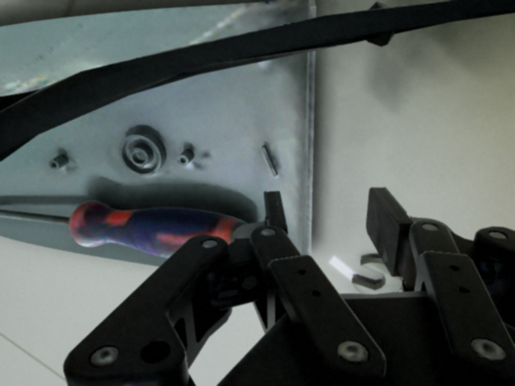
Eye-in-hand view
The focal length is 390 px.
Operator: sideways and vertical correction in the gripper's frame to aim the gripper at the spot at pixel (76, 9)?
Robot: left 5.3 in, up 3.4 in
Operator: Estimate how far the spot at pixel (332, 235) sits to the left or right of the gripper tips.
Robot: right 0.8 in
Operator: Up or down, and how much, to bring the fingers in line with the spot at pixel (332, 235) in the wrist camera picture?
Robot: down 2.0 in
